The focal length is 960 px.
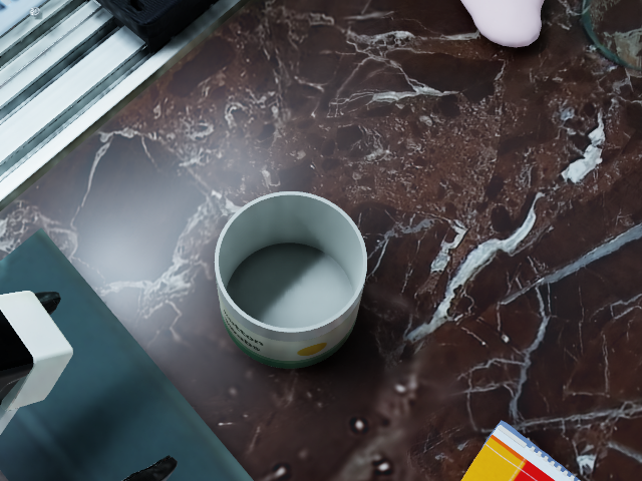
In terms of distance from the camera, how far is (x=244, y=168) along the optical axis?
1.904 ft

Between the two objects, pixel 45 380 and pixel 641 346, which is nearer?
pixel 45 380

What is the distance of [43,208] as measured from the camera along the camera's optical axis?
1.850ft

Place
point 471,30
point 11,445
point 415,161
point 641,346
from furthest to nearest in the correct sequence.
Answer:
1. point 471,30
2. point 415,161
3. point 641,346
4. point 11,445

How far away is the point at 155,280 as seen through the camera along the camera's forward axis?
549 mm

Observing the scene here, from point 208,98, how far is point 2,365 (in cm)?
32.0

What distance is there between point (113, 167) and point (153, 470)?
223mm

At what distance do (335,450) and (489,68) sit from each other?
26.6 cm

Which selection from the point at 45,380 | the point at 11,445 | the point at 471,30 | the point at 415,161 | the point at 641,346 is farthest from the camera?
the point at 471,30

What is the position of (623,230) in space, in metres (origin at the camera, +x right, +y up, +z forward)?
(0.181, 0.006, 0.575)

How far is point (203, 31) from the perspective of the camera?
2.033 ft

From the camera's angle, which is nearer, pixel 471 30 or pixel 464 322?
pixel 464 322

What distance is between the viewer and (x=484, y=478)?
48.8 centimetres

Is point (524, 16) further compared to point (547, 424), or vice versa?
point (524, 16)

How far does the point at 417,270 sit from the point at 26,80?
27.0 cm

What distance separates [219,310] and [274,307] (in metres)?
0.031

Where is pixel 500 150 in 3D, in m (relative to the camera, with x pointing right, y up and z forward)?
(0.111, 0.056, 0.593)

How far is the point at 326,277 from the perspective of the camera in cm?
55.1

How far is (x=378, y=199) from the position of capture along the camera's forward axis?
57.6 cm

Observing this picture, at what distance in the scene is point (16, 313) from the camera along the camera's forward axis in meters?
0.329

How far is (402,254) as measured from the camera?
56.2 cm

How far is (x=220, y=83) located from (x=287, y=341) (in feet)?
0.647

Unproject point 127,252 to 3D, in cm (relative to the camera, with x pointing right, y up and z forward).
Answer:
(-11.2, -0.7, 55.5)
